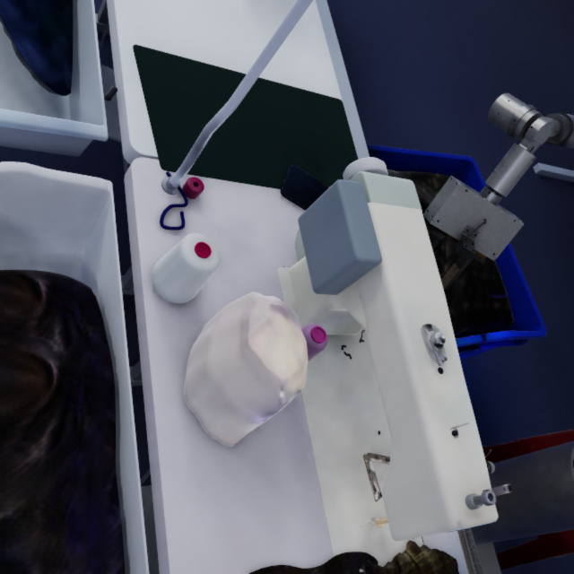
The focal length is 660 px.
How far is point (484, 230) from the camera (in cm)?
114.4
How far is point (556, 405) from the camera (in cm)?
261.0
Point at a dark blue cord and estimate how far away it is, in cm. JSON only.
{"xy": [168, 228], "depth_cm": 107.2}
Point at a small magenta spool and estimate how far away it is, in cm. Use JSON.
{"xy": [195, 184], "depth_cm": 112.3}
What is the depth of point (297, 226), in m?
1.23
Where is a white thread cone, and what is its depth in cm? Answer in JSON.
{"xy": [186, 273], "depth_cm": 96.0}
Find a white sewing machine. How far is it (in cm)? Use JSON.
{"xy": [360, 280], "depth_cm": 101.6}
